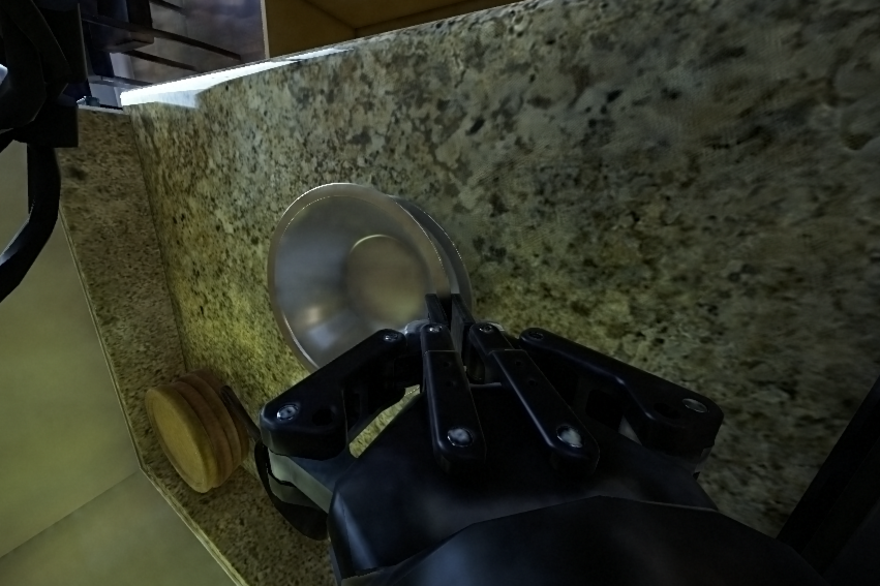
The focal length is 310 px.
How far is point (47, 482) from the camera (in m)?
0.483
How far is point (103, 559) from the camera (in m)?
0.460
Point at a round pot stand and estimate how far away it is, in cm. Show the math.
Position in the image: (214, 438)
Edge pixels: (184, 382), (226, 478)
Apparent span = sqrt((226 - 184)^2 + (478 - 382)^2) = 105 px
True span ≈ 16.9 cm
Distance from the camera = focal length * true span / apparent span = 310 * 16.9 / 105 = 49.9 cm
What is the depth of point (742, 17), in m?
0.134
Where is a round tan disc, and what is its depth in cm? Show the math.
Position in the image: (182, 444)
Edge pixels: (157, 386), (208, 490)
Apparent span = sqrt((208 - 157)^2 + (490 - 386)^2) = 116 px
True span ≈ 18.0 cm
Distance from the camera = focal length * true span / apparent span = 310 * 18.0 / 116 = 48.1 cm
